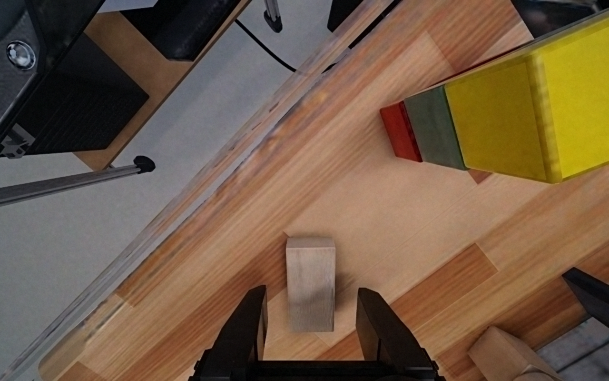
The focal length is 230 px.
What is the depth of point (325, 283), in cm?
13.6
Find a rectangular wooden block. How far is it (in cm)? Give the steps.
Position in the image: (319, 315)
Edge pixels: (310, 237), (310, 332)
Span in pixels = 332 - 237 = 95 px
True span: about 6.2 cm
Depth = focal length * true span / span in pixels = 230 * 6.2 / 95 = 15.0 cm
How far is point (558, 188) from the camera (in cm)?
13.8
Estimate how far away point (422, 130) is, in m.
0.09
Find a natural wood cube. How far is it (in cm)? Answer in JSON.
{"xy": [490, 350], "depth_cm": 15.4}
